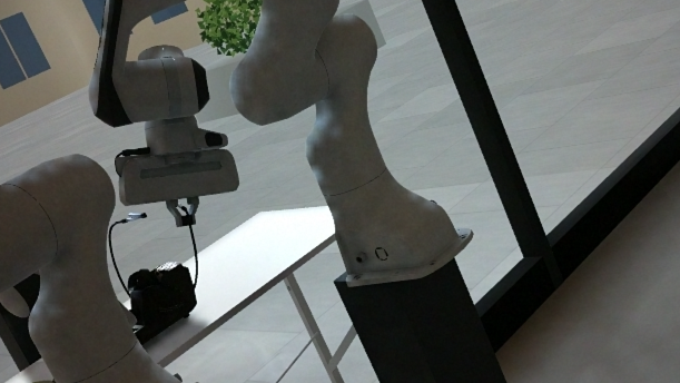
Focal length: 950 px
What's the camera depth reading for the point at (377, 303)? A rough figure will do.
5 ft
the depth at the point at (600, 347)? A rough figure will do.
8 ft
Could you estimate how far the point at (314, 244) is from the camera? A rough figure will do.
6 ft
Does the point at (275, 252) fall at a range of less than 10 ft from the camera?
yes
Which is the closer of the two, the point at (218, 246) or the point at (106, 308)?
the point at (106, 308)
Is distance camera to the point at (384, 364) smaller than 3 ft?
no
